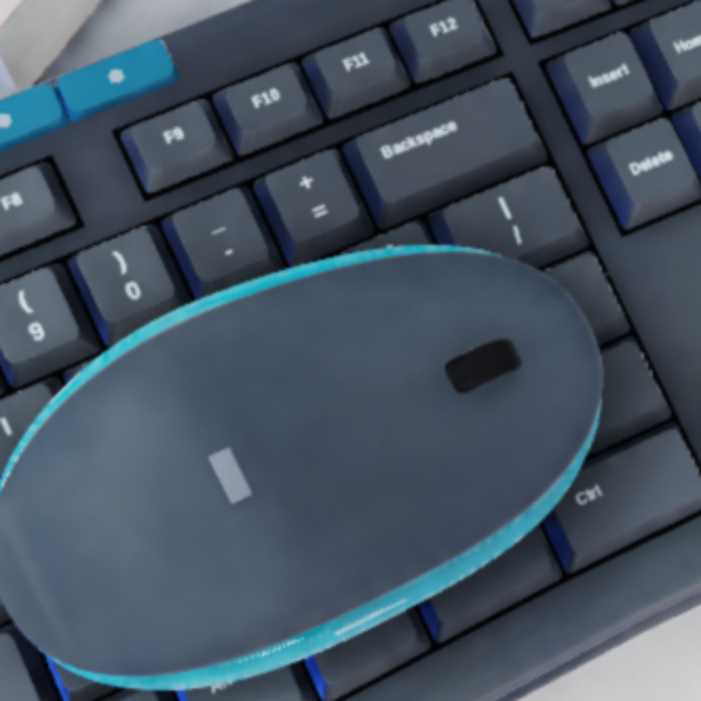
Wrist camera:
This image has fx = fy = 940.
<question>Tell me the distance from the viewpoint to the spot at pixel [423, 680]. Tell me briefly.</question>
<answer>Roughly 165 millimeters from the viewpoint.</answer>
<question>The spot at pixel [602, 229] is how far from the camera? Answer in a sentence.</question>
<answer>The spot at pixel [602, 229] sits about 192 millimeters away.</answer>
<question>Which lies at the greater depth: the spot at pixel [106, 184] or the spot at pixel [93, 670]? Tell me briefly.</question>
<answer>The spot at pixel [106, 184], I'd say.</answer>
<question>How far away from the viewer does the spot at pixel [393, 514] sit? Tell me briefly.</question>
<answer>Somewhere near 137 millimeters.</answer>
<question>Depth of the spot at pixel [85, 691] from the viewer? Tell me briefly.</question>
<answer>Close to 159 millimeters.</answer>
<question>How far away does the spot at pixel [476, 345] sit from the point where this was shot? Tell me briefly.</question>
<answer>Roughly 152 millimeters.</answer>
